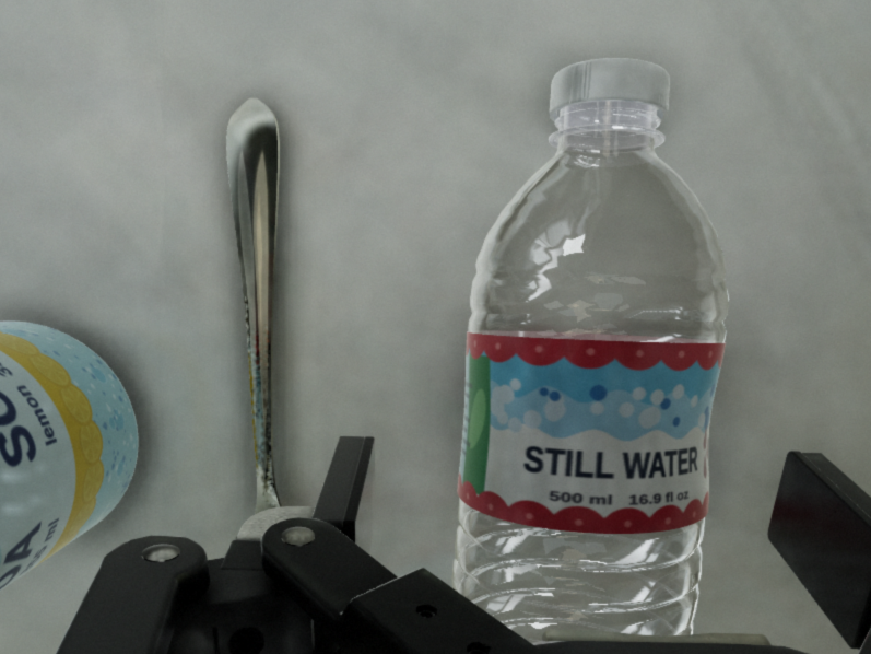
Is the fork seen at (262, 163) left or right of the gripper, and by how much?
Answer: About 7.6 cm left.
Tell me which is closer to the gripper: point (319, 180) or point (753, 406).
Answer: Point (753, 406) is the nearer one.
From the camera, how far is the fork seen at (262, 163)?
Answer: Its depth is about 20.6 cm.
